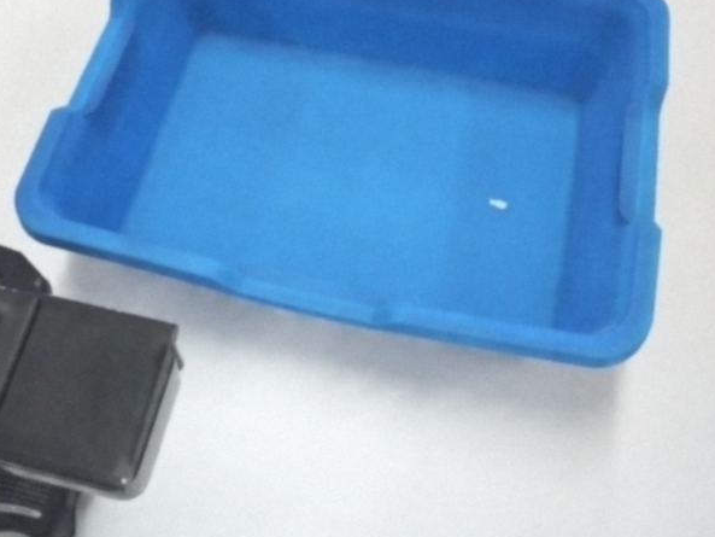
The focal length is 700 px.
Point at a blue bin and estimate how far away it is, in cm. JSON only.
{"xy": [291, 175], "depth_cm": 44.5}
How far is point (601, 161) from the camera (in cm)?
40.2
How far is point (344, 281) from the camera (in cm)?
41.5
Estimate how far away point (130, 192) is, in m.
0.436
